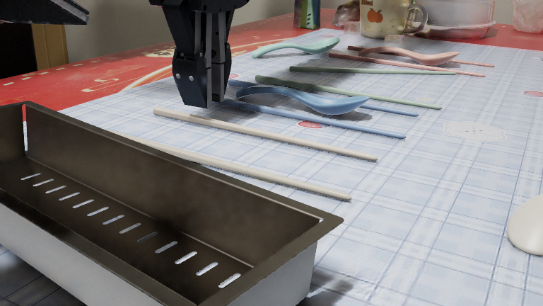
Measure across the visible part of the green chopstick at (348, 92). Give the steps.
Real size: about 22.9 cm
Endpoints: (255, 77), (441, 108)
Apparent size = sqrt((441 - 255)^2 + (108 - 77)^2) = 189 px
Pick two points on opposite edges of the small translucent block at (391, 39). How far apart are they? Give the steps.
Real size: about 3.8 cm
Endpoints: (384, 39), (405, 39)
Apparent size = 405 - 384 = 21 px
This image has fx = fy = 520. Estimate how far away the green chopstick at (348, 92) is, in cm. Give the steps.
Depth = focal length * real size / apparent size = 520 * 22.9 / 189 = 63.0 cm
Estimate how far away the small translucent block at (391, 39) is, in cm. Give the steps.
Depth = focal length * real size / apparent size = 520 * 3.8 / 21 = 94.1 cm
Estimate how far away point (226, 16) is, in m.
0.49
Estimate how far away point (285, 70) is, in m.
0.73
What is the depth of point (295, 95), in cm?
54.8
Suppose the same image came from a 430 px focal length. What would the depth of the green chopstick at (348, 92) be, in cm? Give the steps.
Depth = focal length * real size / apparent size = 430 * 22.9 / 189 = 52.1 cm
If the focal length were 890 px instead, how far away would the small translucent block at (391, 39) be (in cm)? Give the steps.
Depth = focal length * real size / apparent size = 890 * 3.8 / 21 = 161.0 cm
